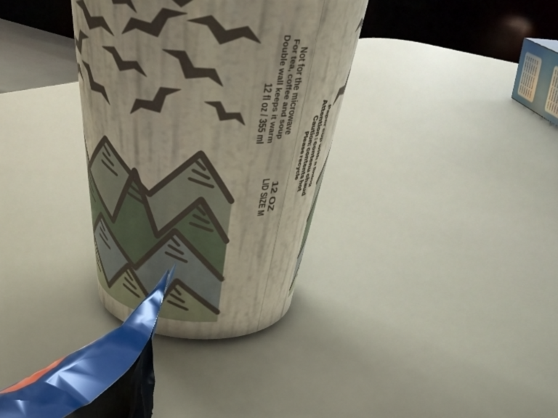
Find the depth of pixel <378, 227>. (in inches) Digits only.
12.6
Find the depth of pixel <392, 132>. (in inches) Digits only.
17.7
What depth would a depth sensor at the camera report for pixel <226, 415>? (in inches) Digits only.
7.8
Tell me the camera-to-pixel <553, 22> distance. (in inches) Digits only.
47.9
